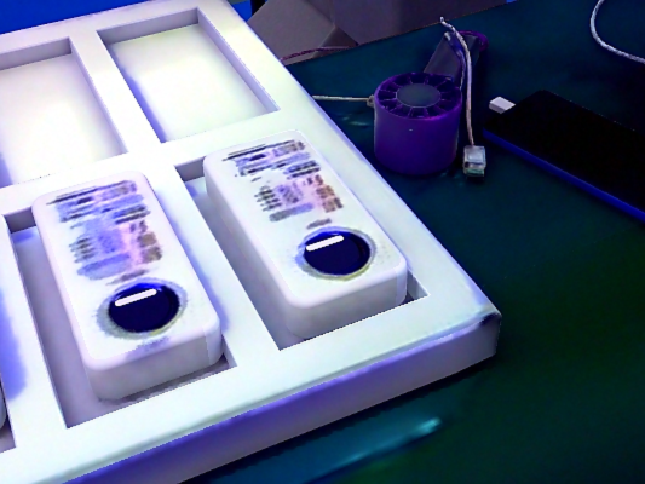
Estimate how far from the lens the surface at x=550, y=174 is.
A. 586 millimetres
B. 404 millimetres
A.
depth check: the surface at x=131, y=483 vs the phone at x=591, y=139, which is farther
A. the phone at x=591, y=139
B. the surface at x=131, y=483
A.
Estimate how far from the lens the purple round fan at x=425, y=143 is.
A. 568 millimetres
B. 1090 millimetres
A.
